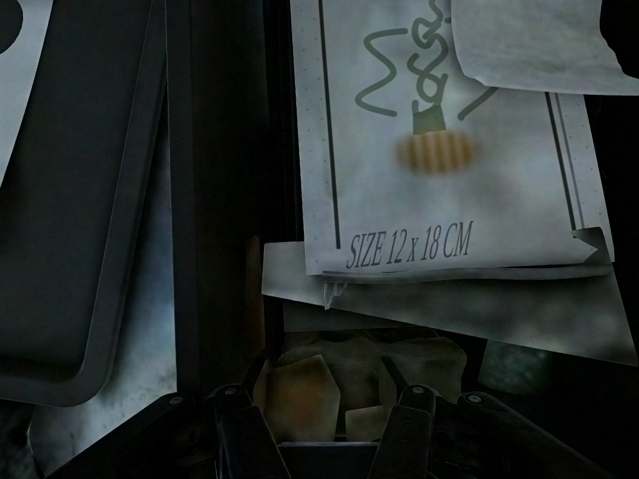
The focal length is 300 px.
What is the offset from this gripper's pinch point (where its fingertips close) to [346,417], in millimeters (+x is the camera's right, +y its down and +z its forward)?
(12, 17, -10)

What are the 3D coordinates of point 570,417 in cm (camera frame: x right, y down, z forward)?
(16.4, 11.6, 19.8)

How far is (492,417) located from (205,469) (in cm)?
11.1

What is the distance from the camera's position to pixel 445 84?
0.493 feet

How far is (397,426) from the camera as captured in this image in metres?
0.084

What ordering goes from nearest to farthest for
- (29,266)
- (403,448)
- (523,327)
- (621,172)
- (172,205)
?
(403,448)
(172,205)
(523,327)
(621,172)
(29,266)

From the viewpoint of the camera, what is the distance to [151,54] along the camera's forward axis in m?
0.208

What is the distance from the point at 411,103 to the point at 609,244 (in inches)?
4.49

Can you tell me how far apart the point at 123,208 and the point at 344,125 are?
0.525 ft

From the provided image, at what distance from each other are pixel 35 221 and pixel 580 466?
308 mm

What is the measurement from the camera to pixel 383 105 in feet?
0.495

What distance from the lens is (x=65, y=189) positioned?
216 mm

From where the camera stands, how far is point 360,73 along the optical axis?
0.154 m

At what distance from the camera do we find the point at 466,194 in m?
0.144

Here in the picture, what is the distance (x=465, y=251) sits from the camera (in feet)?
0.460

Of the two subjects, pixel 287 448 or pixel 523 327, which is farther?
pixel 523 327

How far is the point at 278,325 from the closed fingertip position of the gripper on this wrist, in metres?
0.080

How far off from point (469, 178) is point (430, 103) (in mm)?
42

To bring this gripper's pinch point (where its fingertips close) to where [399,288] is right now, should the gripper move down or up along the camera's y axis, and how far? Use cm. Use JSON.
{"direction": "up", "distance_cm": 4.9}

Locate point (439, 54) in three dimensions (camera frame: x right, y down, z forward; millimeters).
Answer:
(60, -93, 152)

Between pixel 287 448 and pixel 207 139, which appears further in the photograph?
pixel 207 139

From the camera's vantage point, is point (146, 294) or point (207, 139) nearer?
point (207, 139)

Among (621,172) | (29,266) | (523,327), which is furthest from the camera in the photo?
(29,266)

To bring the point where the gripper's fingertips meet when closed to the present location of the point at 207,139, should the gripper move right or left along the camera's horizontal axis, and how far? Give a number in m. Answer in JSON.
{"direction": "left", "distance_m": 0.051}

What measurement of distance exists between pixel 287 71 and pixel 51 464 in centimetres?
33.8

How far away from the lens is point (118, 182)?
0.675ft

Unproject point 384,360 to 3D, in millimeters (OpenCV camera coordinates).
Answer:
(32, 60, 151)
